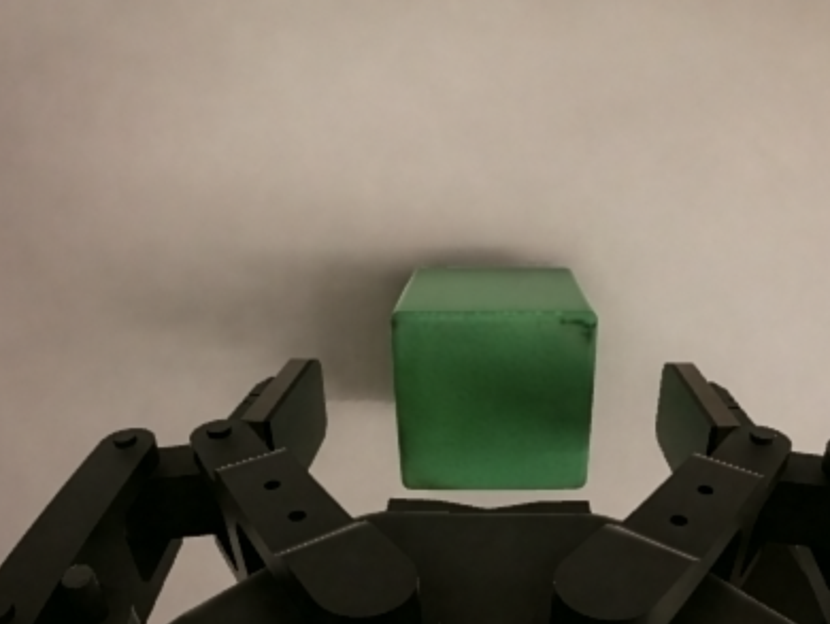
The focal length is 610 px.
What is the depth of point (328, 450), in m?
0.20
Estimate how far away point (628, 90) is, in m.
0.16
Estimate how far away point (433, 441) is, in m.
0.14
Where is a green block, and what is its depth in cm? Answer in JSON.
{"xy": [490, 367], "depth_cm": 13.8}
